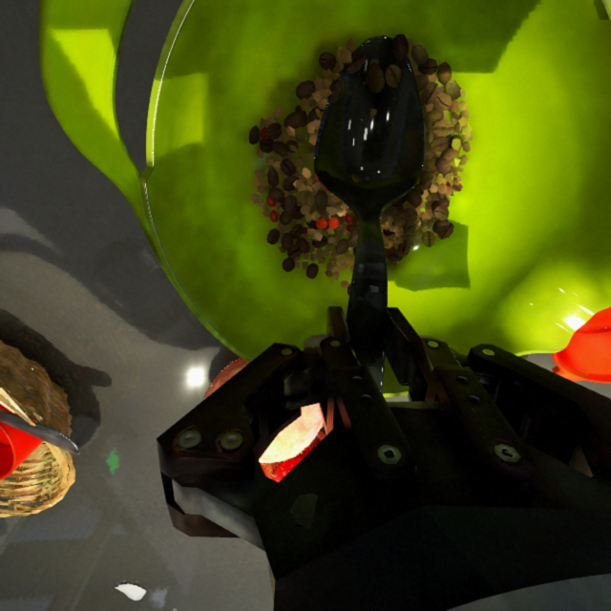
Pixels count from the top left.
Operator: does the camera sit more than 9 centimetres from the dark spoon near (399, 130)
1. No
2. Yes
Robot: 2.
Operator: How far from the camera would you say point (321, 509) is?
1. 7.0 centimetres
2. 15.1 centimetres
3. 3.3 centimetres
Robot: 1.
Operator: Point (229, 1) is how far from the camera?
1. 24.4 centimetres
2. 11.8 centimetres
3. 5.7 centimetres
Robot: 2.
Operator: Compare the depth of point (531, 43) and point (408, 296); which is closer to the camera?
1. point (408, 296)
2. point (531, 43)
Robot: 2.
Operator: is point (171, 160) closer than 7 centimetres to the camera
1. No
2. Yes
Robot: 1.
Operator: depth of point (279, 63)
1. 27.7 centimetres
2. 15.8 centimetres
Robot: 2.
